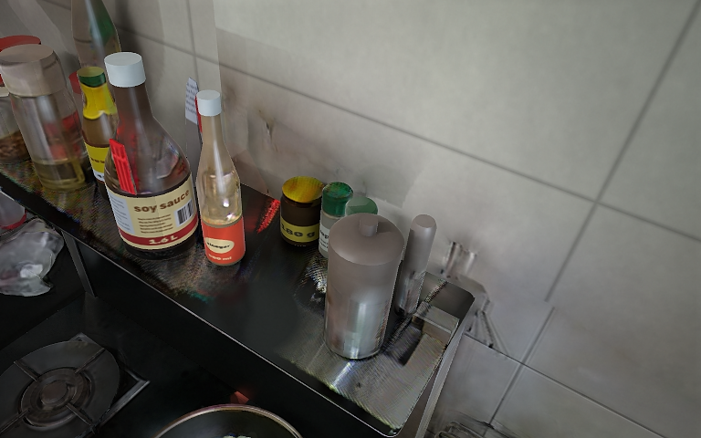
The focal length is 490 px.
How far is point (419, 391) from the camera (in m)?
0.569
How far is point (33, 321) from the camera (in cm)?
117.0
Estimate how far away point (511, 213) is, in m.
0.596
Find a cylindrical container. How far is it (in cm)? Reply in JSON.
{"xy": [361, 324], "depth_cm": 55.0}
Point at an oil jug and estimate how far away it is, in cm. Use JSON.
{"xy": [58, 171], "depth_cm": 76.3}
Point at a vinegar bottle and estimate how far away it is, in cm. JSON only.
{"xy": [217, 163], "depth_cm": 59.4}
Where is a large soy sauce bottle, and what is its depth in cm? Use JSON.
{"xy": [157, 172], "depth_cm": 60.6}
